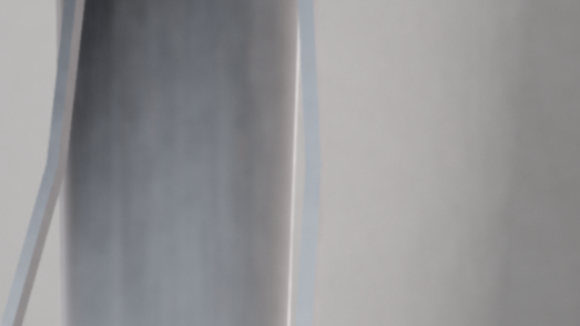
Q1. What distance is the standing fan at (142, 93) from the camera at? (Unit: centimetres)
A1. 11.9 cm

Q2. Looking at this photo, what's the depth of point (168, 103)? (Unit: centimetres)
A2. 11.9 cm

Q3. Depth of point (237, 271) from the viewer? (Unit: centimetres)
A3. 12.5 cm

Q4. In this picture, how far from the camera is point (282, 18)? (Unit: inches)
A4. 4.9 in

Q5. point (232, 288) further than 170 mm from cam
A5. no

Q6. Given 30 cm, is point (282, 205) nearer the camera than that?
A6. yes

